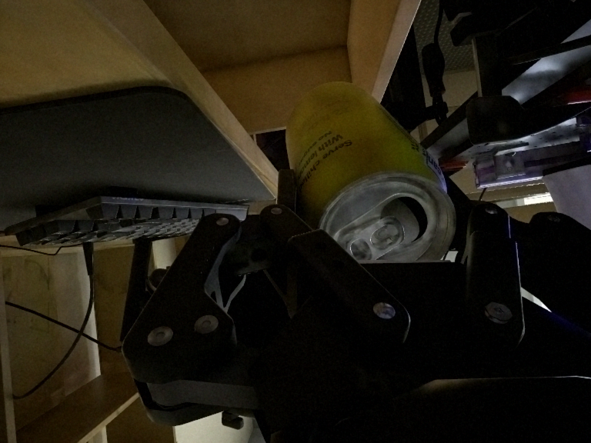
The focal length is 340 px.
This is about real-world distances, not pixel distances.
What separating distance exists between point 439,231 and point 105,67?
0.460 ft

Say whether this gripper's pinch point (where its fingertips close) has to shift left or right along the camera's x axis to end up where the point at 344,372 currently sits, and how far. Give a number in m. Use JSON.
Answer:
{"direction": "left", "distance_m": 0.021}

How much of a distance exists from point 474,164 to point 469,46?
153.0 cm

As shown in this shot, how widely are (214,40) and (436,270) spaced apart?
369mm

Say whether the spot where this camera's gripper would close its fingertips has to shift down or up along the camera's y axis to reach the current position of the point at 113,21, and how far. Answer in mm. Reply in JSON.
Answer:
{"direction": "up", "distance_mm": 41}

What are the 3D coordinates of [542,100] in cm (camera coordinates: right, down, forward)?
(21.3, -10.5, 29.4)

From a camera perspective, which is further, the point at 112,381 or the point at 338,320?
the point at 112,381

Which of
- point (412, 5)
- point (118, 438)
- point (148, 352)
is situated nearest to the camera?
point (148, 352)

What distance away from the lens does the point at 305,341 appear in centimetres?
7.7

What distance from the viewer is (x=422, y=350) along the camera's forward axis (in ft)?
0.24

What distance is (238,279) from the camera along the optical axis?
0.12m

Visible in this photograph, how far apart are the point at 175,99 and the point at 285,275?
0.296ft

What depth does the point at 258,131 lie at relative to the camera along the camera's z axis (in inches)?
16.58

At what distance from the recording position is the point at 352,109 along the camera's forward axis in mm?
162

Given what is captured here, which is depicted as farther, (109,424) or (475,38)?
(109,424)

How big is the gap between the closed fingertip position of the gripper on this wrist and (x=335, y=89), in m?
0.06

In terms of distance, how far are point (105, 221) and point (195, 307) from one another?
26.8cm

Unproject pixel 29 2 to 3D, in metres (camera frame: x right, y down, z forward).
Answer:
(-0.070, -0.057, 0.089)

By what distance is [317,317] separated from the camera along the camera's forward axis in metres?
0.08

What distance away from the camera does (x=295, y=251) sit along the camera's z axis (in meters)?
0.10

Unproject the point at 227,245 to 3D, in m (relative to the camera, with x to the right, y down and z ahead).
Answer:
(-0.022, 0.008, 0.108)

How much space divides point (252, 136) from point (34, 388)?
2.934ft

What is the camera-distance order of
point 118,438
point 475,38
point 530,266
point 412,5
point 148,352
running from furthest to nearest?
point 118,438
point 475,38
point 412,5
point 530,266
point 148,352

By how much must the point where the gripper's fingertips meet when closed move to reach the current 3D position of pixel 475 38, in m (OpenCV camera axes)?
(0.113, -0.127, 0.101)

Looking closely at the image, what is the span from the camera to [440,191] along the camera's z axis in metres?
0.12

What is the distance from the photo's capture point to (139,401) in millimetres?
1239

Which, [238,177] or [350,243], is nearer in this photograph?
[350,243]
